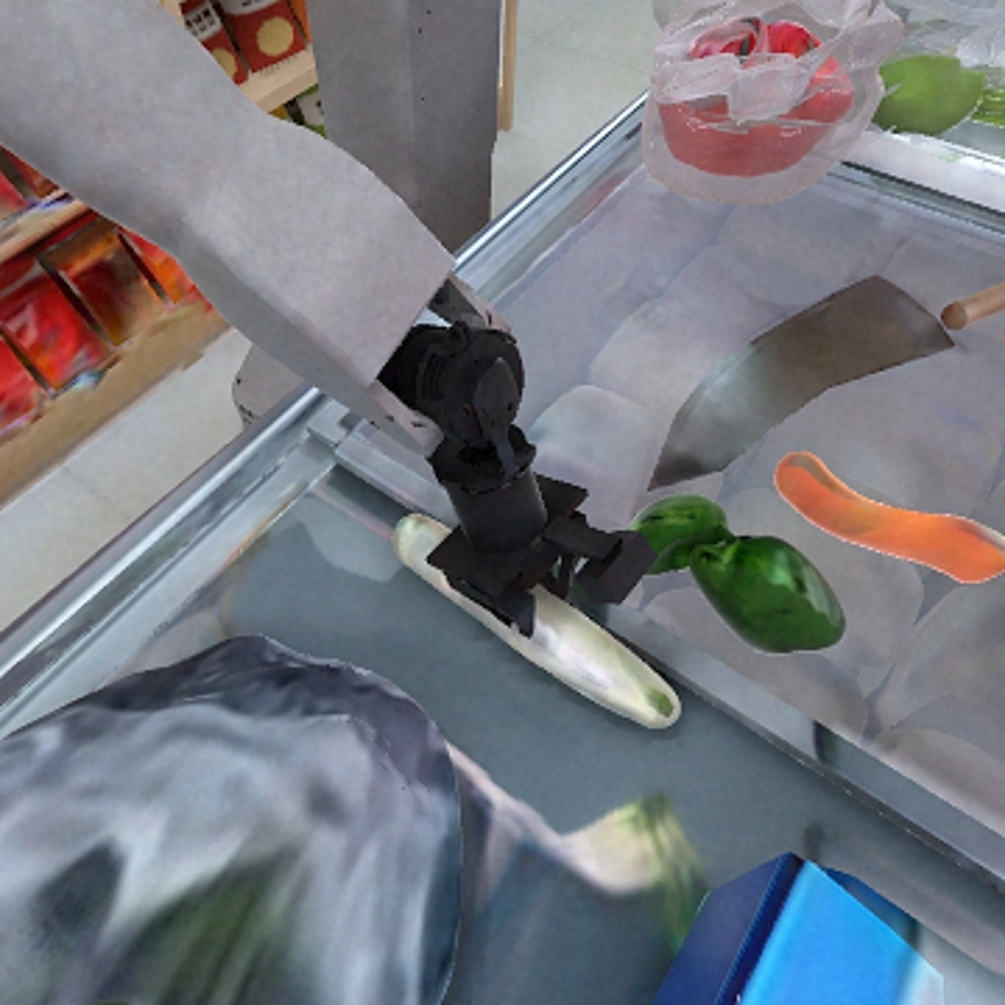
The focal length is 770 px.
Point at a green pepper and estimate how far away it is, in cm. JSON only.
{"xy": [730, 576], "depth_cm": 53.9}
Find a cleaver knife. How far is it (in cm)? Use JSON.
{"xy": [730, 389], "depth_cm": 73.7}
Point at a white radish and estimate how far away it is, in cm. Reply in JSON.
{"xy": [576, 660], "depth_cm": 55.0}
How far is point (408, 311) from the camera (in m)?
0.408
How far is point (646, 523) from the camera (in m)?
0.576
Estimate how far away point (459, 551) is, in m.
0.523
